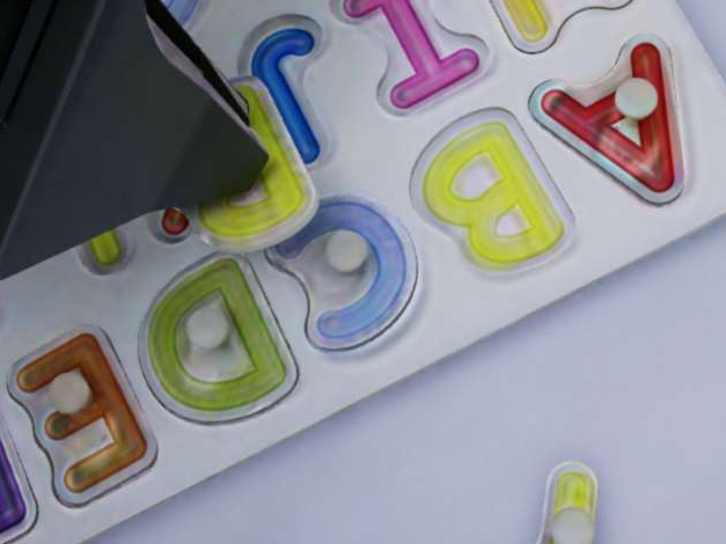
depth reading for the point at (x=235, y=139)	29.9 cm
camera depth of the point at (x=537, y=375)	37.0 cm
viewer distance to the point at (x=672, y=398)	36.2 cm
